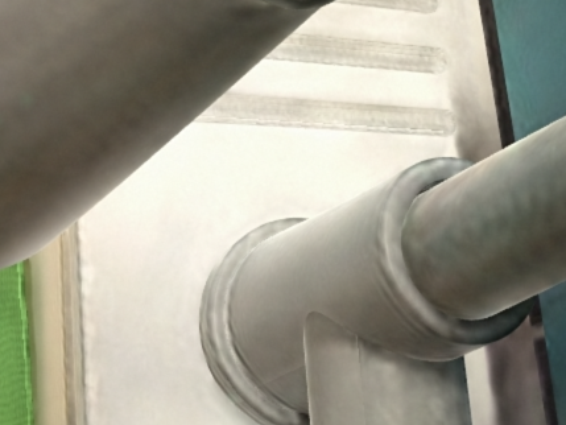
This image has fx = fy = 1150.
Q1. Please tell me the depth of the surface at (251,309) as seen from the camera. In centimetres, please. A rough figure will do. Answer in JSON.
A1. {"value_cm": 25}

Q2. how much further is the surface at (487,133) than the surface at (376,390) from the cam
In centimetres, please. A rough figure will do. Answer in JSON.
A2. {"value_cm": 10}

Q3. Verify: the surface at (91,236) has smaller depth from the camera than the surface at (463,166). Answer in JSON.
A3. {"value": false}

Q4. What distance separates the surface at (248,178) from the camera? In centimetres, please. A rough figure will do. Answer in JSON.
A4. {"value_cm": 28}

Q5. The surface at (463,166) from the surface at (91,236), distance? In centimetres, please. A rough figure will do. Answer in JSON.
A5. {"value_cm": 9}

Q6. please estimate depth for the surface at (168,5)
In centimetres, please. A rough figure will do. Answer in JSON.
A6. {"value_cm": 9}

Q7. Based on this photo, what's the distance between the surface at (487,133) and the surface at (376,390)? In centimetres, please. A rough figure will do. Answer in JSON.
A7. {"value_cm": 12}

